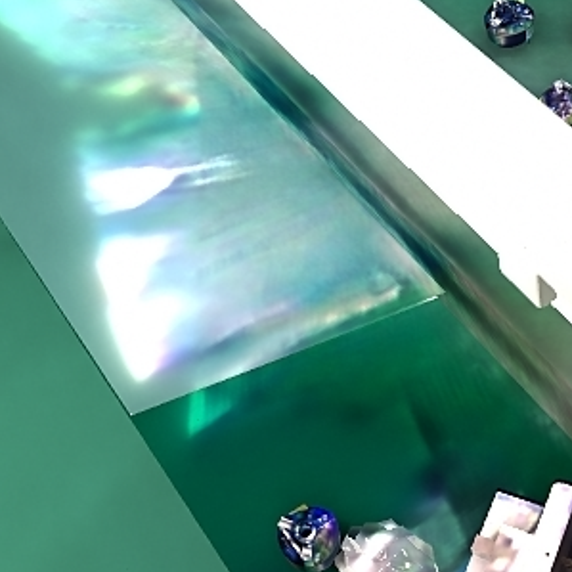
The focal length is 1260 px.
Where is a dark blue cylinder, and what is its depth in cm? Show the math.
Location: (507, 27)
Edge pixels: (488, 11), (531, 32)
Size in pixels = √((531 − 488)² + (32 − 11)²) = 48 px
Actual size ≈ 6.4 cm
Depth = focal length × actual size / size in pixels = 1260 × 6.4 / 48 = 168.0 cm
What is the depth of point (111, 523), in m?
2.229
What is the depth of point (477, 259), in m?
1.498
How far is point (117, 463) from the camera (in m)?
2.297
